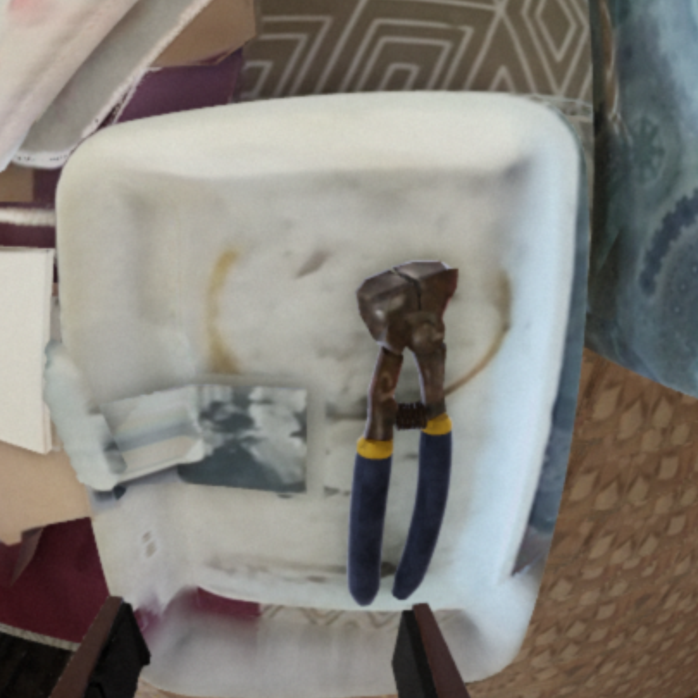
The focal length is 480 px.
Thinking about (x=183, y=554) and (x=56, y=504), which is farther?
(x=183, y=554)

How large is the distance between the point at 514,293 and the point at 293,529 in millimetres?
183

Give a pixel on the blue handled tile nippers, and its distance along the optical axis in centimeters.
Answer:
[416,324], 21.8 centimeters

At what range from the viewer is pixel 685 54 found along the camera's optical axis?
6.86 inches

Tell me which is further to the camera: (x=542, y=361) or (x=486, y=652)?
(x=486, y=652)

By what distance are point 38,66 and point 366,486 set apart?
0.257 m

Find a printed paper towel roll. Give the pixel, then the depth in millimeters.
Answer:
[21, 6], 124 millimeters

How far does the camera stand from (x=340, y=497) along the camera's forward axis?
0.267 m

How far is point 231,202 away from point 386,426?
13.4 cm

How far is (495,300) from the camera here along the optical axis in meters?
0.241

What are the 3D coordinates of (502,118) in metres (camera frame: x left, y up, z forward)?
(-0.068, 0.096, 0.180)

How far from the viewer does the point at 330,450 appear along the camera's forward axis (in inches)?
10.14

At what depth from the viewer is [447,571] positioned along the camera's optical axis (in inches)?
11.47

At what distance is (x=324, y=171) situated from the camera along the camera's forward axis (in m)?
0.210

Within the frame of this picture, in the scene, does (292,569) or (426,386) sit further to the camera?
(292,569)

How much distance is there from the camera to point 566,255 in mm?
201

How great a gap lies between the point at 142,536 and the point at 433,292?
0.207m

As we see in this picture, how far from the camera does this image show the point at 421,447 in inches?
9.71

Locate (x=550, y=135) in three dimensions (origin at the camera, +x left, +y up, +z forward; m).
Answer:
(-0.093, 0.092, 0.185)
